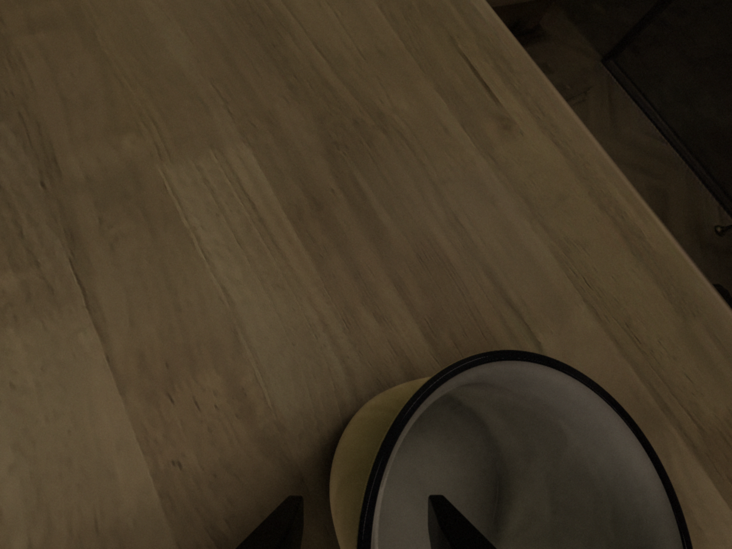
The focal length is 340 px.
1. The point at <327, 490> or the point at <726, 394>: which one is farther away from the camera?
point at <726, 394>
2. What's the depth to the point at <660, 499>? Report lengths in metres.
0.100
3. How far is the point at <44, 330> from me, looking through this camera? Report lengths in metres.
0.148
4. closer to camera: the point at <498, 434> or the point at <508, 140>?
point at <498, 434>
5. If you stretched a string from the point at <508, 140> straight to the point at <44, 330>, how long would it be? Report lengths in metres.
0.302
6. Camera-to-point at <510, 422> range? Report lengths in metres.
0.147
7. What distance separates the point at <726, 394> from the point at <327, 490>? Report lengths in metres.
0.271
